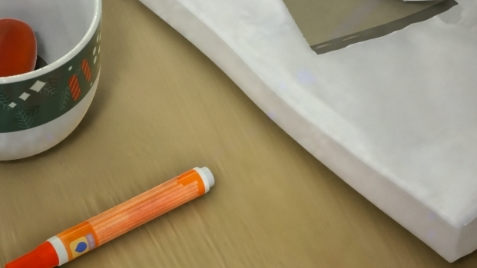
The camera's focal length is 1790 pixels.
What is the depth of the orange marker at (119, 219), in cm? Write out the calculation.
Actual span: about 10.4 cm
Edge pixels: (56, 251), (211, 173)
Span in pixels = sqrt((211 - 56)^2 + (251 - 173)^2) = 174 px
Depth = focal length * actual span / span in pixels = 1790 * 10.4 / 174 = 107.0 cm
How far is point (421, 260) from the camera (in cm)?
100.8
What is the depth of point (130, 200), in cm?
101.2
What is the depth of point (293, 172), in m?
1.049
